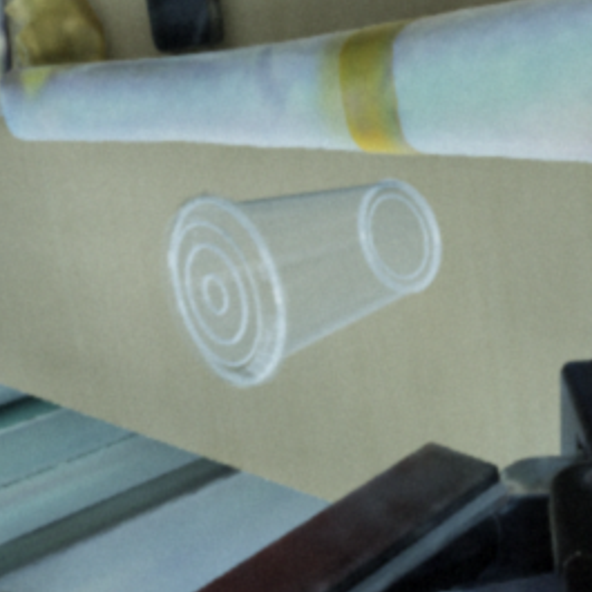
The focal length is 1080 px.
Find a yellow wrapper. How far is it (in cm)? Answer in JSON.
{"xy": [61, 7], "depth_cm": 78.7}
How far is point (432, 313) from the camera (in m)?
0.586
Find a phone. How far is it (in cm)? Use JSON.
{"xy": [177, 18], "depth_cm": 69.0}
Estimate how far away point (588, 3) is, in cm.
37.1
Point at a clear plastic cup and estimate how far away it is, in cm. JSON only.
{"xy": [351, 240], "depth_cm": 52.2}
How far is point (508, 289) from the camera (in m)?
0.538
